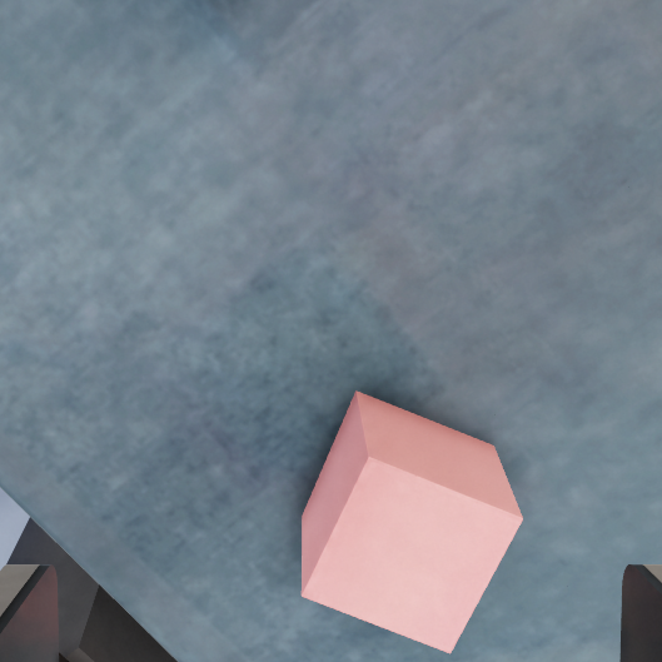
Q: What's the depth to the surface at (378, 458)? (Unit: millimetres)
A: approx. 420 millimeters
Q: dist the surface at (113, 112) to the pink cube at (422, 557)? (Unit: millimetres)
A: approx. 230 millimeters
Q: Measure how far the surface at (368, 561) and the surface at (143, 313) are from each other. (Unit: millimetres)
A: approx. 149 millimeters
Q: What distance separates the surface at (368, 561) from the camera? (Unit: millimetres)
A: approx. 432 millimeters
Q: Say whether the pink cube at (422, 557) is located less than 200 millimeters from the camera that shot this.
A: no
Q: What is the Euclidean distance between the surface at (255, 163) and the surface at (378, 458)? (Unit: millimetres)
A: approx. 138 millimeters
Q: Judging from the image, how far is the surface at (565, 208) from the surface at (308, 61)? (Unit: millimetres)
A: approx. 130 millimeters
